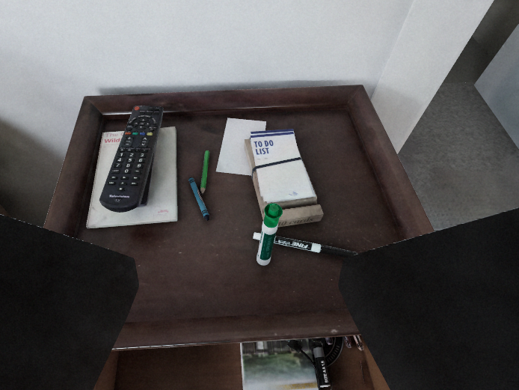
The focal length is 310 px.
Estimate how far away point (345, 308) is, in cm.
37.0
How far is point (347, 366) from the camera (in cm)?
43.6
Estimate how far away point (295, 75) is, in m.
0.579
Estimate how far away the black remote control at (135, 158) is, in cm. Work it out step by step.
Physical size ≈ 5.0 cm
Edges: (116, 152), (151, 163)
Size in pixels = √((151 - 116)² + (163 - 152)²) = 37 px
Depth = focal length · physical size / size in pixels = 310 · 5.0 / 37 = 41.9 cm
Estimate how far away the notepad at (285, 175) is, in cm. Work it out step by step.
Physical size ≈ 8.1 cm
Edges: (254, 184), (306, 170)
Size in pixels = √((306 - 254)² + (184 - 170)²) = 54 px
Depth = focal length · physical size / size in pixels = 310 · 8.1 / 54 = 46.5 cm
